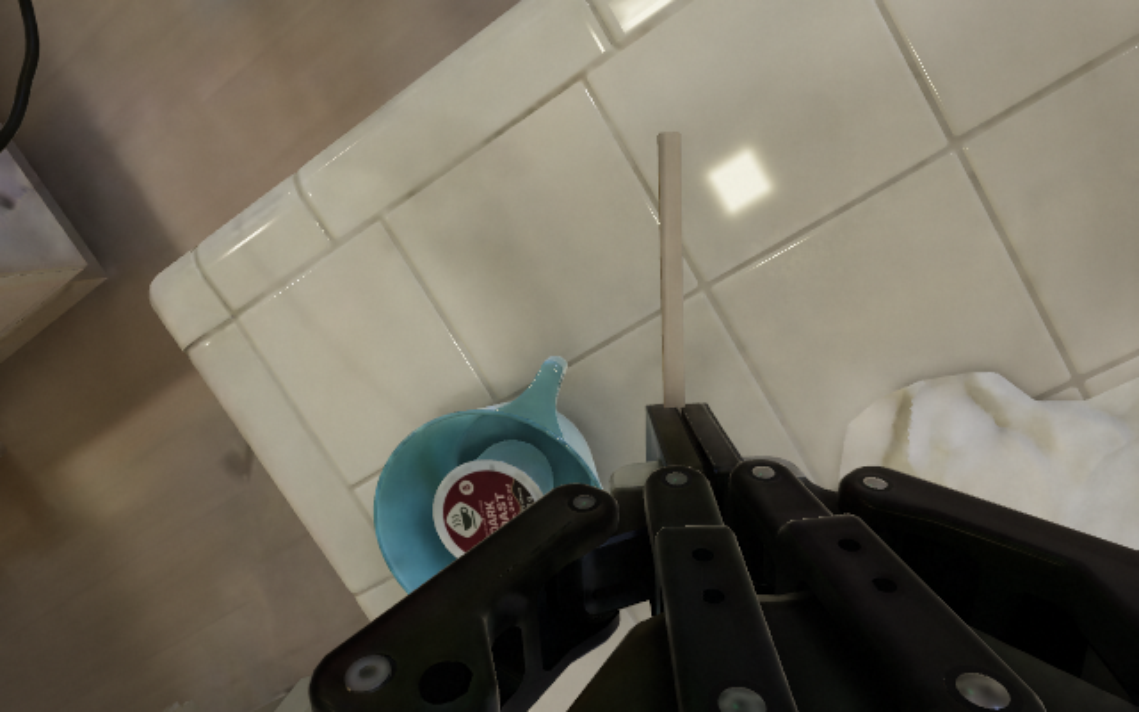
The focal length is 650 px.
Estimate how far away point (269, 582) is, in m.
1.507
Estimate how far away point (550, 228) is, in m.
0.294
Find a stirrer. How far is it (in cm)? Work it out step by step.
Location: (666, 178)
Edges: (669, 132), (673, 407)
Apparent size = sqrt((673 - 669)^2 + (407 - 132)^2) = 275 px
Actual size: about 6.5 cm
Distance from the camera = focal length * actual size / apparent size = 650 * 6.5 / 275 = 15.4 cm
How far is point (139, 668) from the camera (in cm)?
162.9
